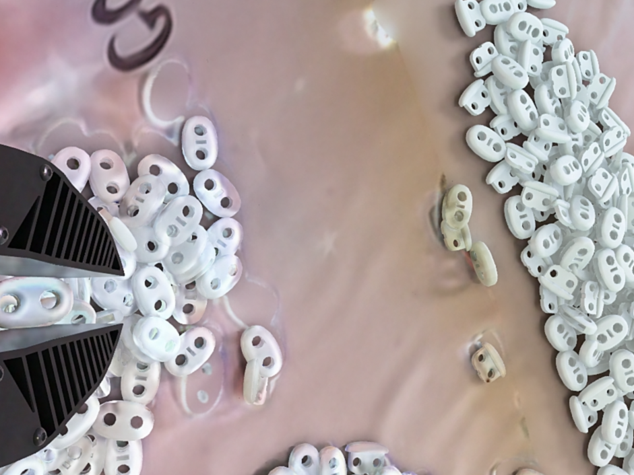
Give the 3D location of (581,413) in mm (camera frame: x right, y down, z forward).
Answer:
(140, 93, 331)

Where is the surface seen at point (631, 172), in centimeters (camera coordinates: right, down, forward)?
(17.2, -3.5, 34.1)

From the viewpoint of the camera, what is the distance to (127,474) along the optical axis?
0.251m

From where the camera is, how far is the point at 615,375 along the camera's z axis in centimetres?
32.9

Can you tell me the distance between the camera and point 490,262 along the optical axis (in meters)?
0.309

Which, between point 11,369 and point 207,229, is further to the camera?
point 207,229

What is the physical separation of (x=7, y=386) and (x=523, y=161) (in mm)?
269

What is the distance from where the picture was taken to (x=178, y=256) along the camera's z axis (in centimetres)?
25.9

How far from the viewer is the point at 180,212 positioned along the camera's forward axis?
25.2 centimetres

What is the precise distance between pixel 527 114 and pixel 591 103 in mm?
54

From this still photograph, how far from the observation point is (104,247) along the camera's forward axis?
0.558 ft

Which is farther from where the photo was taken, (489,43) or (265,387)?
(489,43)

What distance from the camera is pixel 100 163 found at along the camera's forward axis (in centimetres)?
25.8

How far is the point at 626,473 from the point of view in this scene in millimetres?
338

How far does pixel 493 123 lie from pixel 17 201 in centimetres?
25.4

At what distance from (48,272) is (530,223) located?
0.245m

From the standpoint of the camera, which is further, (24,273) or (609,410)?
(609,410)

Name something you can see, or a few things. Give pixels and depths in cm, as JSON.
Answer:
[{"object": "white oval disc", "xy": [27, 314], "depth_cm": 17.4}]
